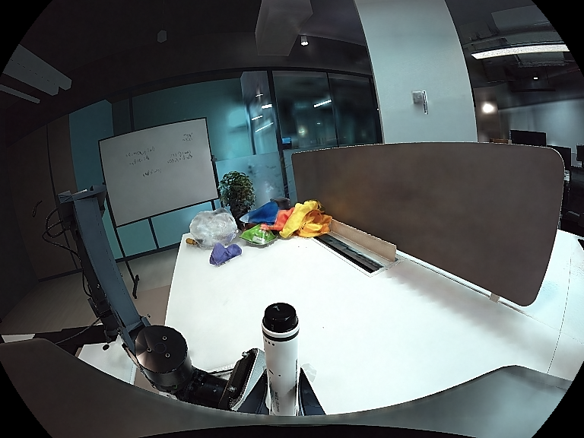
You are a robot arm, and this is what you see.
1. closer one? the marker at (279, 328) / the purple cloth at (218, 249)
The marker.
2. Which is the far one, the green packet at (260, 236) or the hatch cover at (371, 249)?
The green packet.
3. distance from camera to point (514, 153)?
25.2 centimetres.
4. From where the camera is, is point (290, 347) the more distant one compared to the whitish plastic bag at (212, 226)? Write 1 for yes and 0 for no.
0
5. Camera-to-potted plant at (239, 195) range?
106.5 centimetres.
